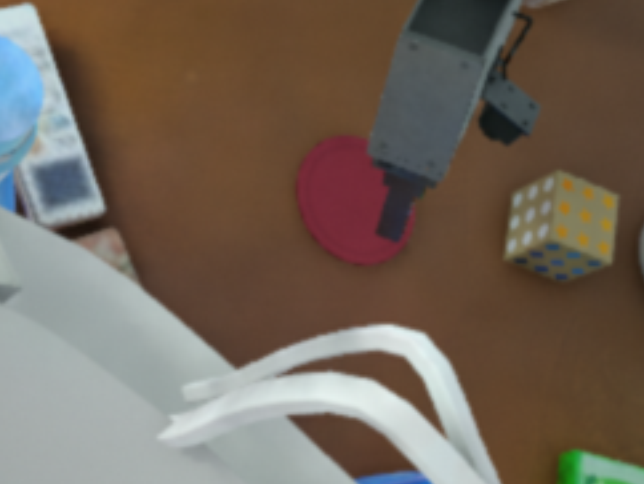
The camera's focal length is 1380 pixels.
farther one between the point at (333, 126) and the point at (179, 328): The point at (333, 126)
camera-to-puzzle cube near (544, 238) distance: 0.932 m
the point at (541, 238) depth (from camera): 0.934 m
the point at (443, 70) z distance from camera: 0.687 m
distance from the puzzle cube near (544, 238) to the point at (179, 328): 0.509 m
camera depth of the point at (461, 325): 0.937 m
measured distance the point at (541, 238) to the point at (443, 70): 0.274 m
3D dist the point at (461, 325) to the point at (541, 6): 0.270 m
